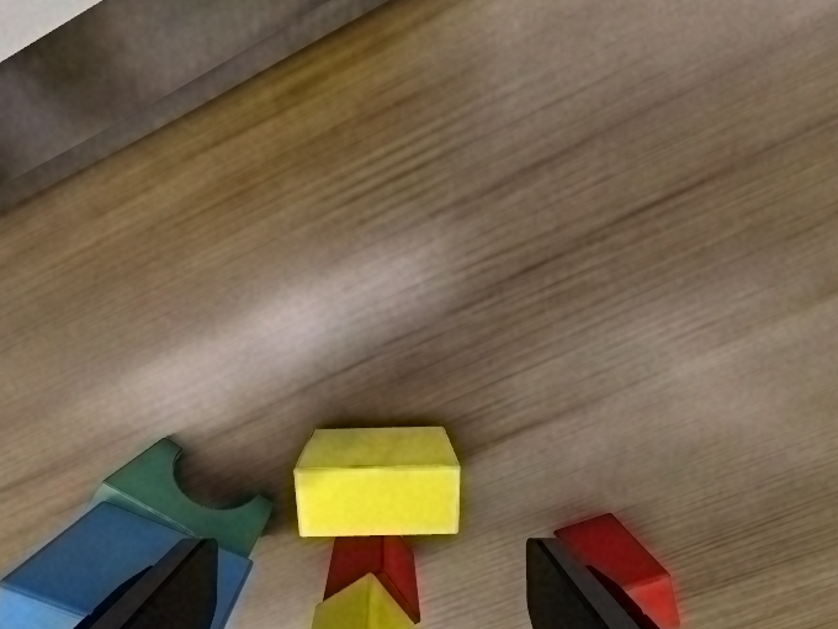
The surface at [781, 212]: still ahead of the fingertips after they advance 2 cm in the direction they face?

Yes.

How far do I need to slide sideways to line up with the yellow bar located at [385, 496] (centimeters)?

Right 0.3 cm.

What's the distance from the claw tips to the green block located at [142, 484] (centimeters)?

Approx. 9.8 cm.

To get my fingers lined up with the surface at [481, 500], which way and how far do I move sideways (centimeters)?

Right 5.0 cm.

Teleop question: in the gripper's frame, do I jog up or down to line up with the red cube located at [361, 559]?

Down.

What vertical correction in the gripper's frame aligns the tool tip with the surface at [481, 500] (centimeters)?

Down 2.1 cm.

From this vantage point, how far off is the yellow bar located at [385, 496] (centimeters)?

Approx. 10.3 cm.

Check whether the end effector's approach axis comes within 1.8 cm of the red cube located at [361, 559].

No.

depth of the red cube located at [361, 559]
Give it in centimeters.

Approx. 11.9 cm.

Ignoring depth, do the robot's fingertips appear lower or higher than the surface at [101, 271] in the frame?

Lower.

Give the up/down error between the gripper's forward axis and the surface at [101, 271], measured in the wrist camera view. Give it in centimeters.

Up 8.7 cm.

